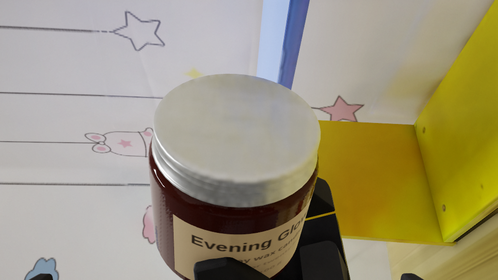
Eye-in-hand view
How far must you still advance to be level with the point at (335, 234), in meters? Around 0.121 m.
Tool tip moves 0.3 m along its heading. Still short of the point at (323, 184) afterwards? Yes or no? No.
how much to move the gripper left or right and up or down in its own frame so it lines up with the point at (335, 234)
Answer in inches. Right: 2.3 in; down: 2.7 in.
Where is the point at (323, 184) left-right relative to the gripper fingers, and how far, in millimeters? Right: 50 mm.
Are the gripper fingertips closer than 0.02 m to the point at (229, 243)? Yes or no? No.
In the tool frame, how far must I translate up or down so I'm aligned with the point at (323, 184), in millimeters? Down: 37 mm.
